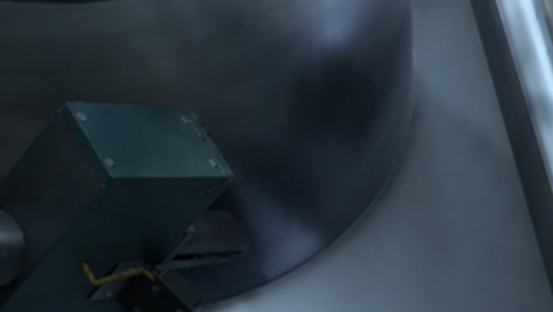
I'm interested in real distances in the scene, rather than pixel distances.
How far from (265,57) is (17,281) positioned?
0.184 meters

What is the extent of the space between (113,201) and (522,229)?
1.172ft

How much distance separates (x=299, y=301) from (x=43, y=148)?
0.945ft

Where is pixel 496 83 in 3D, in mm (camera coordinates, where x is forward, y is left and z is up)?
(1007, -144, 47)

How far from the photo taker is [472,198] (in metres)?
0.966

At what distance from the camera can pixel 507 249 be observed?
938 millimetres

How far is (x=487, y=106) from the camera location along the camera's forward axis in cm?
101.6

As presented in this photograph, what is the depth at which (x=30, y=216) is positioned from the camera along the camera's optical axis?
68.2 cm

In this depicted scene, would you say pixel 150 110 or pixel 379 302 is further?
pixel 379 302

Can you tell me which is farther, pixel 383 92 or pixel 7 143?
pixel 383 92

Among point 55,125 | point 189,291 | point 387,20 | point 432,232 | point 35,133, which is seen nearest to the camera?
point 55,125

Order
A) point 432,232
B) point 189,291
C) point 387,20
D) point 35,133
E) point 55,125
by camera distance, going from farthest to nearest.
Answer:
point 432,232
point 387,20
point 35,133
point 189,291
point 55,125

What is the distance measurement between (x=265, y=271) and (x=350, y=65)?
0.472ft

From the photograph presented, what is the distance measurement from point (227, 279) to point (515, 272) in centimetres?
17.4

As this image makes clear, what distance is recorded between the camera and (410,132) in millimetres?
1006

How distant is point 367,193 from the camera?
0.944 m

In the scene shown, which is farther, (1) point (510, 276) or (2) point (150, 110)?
(1) point (510, 276)

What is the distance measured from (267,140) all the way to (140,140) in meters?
0.158

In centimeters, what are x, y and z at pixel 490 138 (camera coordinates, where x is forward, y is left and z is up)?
(99.7, -13.9, 1.2)

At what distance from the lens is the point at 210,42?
29.96 inches

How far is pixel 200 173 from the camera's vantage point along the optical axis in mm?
698

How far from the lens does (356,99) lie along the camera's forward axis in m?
0.872

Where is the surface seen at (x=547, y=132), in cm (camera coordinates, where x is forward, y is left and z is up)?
(92.6, -16.4, 1.4)
